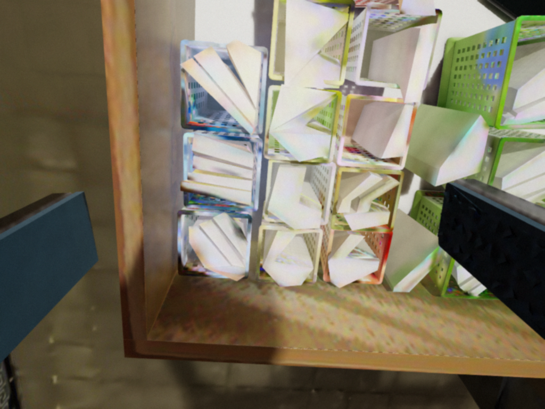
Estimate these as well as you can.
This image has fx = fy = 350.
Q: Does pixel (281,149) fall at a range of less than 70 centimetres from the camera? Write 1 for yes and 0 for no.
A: 1
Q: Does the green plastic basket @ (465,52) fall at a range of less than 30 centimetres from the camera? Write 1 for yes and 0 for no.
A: 0
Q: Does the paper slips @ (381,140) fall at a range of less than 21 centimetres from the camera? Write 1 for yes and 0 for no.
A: 0
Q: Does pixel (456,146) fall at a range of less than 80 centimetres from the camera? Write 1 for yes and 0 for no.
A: 1
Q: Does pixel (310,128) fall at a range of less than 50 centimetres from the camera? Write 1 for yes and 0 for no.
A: 1
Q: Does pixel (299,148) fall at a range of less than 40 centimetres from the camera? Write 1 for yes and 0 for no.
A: 1
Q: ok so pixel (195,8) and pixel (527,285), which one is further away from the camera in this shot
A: Pixel (195,8).
